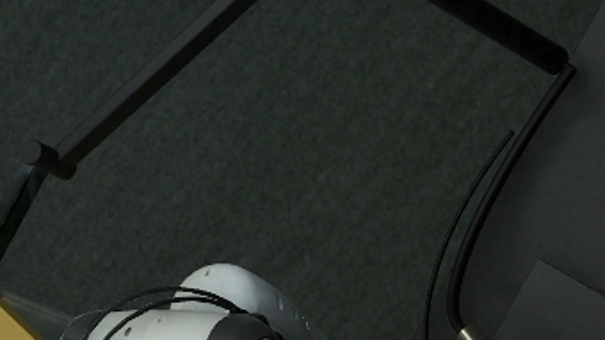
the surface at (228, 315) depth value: 356 cm
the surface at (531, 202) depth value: 426 cm
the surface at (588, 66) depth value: 427 cm
